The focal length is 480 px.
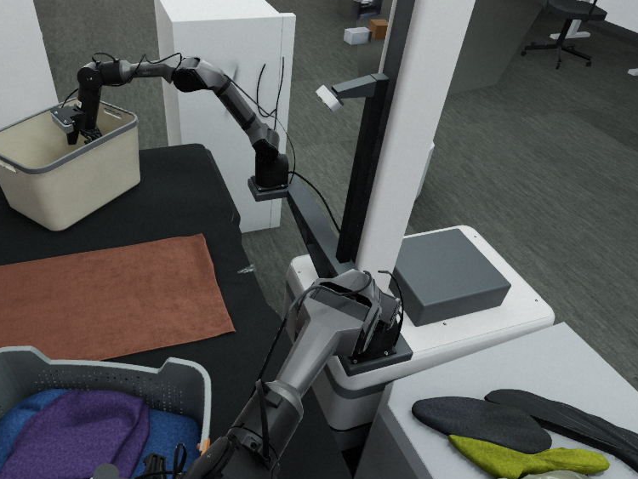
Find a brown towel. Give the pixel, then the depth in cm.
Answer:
[167, 312], 105.8 cm

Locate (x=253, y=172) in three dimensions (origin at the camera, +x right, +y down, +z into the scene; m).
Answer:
(-0.304, -0.312, 2.218)

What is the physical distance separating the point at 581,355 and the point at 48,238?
1439mm

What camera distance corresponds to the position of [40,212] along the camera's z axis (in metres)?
1.17

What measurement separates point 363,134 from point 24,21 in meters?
1.03

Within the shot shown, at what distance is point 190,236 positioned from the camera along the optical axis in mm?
1262

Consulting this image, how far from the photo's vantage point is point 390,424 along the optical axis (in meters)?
1.16

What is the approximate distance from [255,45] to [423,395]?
1384 mm

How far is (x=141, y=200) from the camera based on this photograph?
135.4 centimetres

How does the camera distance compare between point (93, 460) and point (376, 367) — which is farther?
point (376, 367)

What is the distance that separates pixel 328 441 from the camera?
88.8 centimetres

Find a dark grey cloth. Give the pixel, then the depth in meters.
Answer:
(523, 427), 1.122 meters

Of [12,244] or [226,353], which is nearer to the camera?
[226,353]

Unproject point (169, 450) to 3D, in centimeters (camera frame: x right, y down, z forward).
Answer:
(-24.5, 34.5, 77.6)

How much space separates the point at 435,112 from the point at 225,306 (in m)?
0.62

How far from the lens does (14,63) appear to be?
1.33 metres

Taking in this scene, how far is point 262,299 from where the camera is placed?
1.13 metres

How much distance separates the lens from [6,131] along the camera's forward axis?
1195 mm

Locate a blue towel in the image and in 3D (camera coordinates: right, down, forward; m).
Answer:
(19, 419), at (-0.474, 0.285, 0.731)

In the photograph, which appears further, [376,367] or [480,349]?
[480,349]

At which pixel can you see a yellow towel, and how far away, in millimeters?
[489, 452], 1074 millimeters
